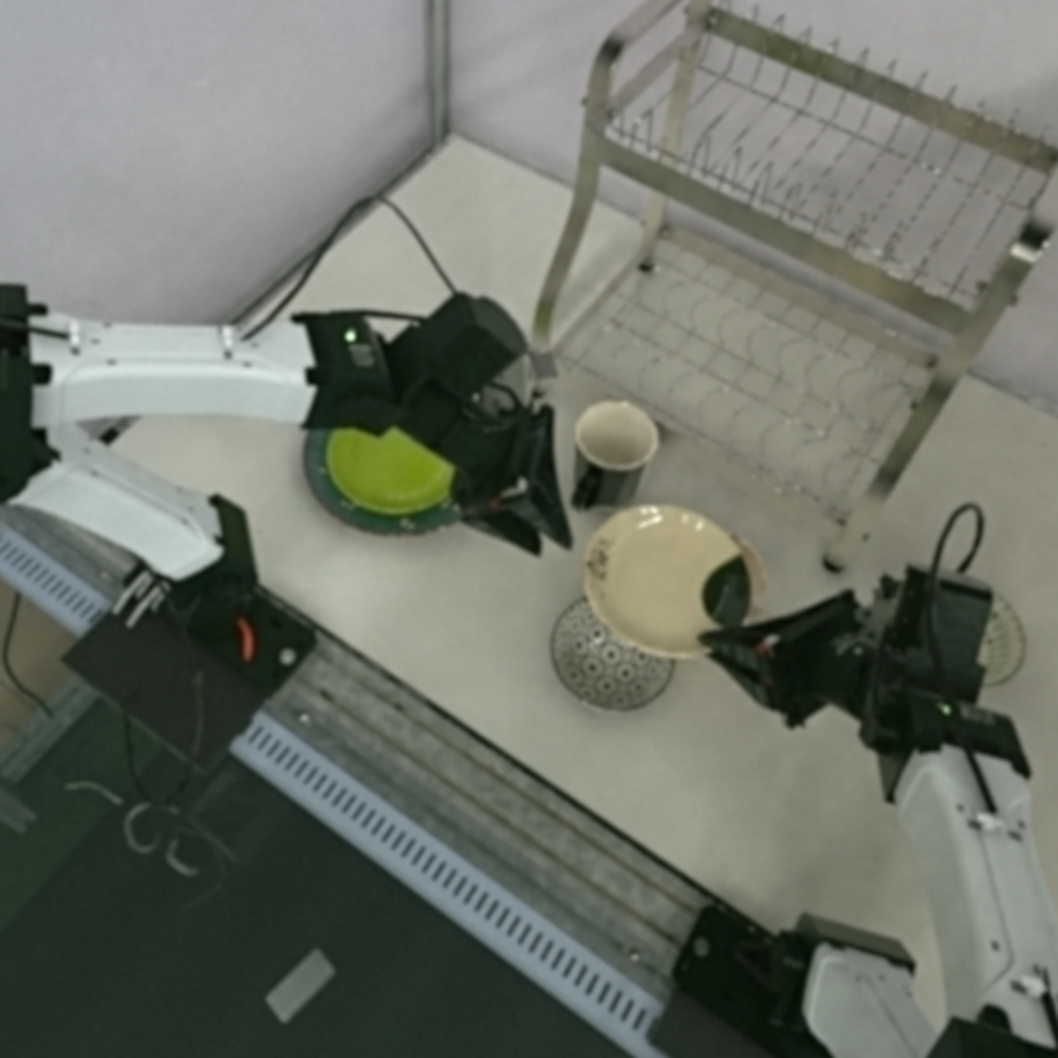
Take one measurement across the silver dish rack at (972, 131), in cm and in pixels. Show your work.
Real size ≈ 38.5 cm
Edge pixels: (580, 151), (975, 357)
Size in pixels = √((975 - 580)² + (357 - 151)²) = 445 px
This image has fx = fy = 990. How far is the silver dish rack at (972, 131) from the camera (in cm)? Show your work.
Depth = focal length · real size / size in pixels = 990 · 38.5 / 445 = 85.7 cm
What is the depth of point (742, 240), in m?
1.323
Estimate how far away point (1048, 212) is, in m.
0.762
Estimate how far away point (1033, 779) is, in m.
0.924
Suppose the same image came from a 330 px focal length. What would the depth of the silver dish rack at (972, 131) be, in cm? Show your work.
Depth = focal length · real size / size in pixels = 330 · 38.5 / 445 = 28.6 cm
